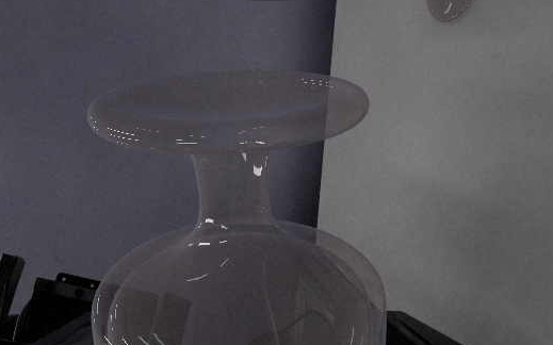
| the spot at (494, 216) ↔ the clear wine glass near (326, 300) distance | 357 millimeters |
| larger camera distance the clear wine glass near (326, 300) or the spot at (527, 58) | the spot at (527, 58) |
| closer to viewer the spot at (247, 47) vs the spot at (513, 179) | the spot at (513, 179) |
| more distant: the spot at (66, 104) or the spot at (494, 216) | the spot at (66, 104) |
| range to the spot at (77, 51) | 666 millimeters |
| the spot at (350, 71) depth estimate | 663 millimeters |
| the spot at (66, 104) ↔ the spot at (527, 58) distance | 529 millimeters |
